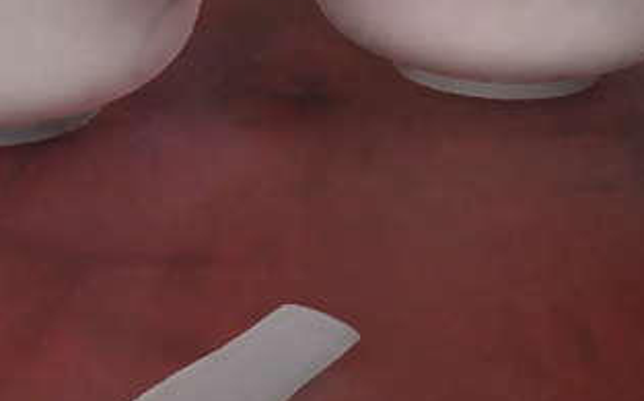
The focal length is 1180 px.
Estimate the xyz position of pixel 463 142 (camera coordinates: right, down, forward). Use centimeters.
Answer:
(3.3, -1.3, 27.8)

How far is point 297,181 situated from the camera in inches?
10.00

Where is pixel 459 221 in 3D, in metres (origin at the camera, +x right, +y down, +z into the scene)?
(0.028, 0.004, 0.238)

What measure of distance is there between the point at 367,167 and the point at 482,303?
64mm

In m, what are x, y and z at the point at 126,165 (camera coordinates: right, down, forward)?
(-0.043, -0.008, 0.260)

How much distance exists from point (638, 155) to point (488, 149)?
0.112ft

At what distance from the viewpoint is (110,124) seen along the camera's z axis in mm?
284

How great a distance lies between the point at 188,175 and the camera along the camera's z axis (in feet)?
0.840

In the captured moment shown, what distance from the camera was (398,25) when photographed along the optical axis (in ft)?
0.925

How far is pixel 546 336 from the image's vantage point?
0.197 metres

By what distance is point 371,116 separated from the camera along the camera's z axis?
0.962 ft

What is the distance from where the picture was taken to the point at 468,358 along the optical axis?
0.623ft

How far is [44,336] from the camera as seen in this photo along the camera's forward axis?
0.193 metres

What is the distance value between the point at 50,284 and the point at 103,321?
1.7 centimetres

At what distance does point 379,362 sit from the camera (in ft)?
0.617
